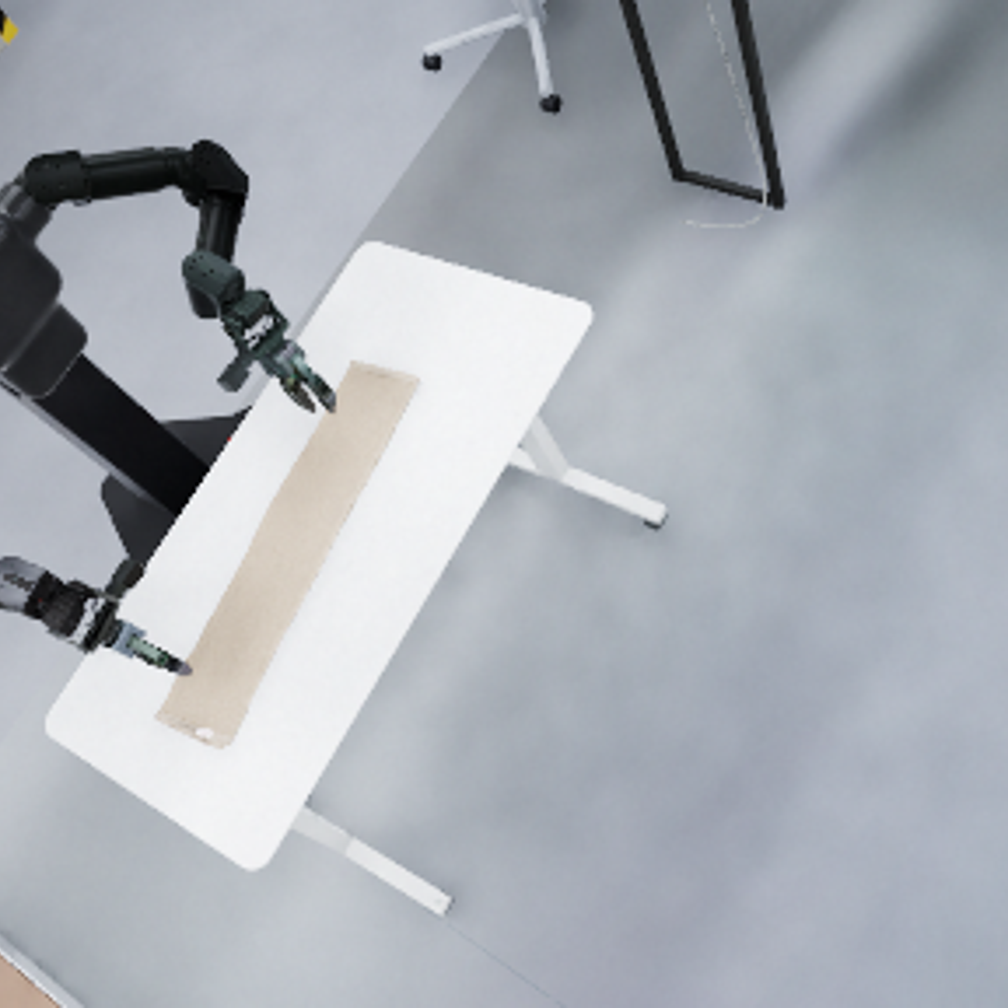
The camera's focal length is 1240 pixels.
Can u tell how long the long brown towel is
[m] about 0.8 meters
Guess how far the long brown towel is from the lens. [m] about 2.3 meters
